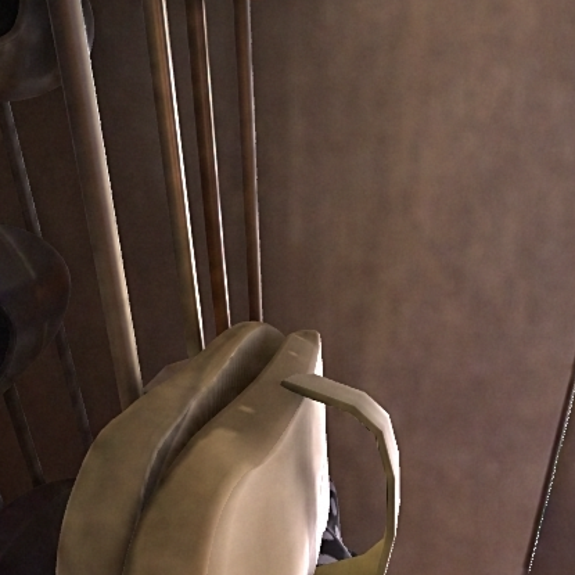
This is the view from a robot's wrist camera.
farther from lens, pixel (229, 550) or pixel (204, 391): pixel (204, 391)
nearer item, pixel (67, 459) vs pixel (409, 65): pixel (409, 65)
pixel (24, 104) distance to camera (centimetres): 37.2
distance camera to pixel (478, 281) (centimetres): 34.8
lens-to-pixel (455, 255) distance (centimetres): 34.7
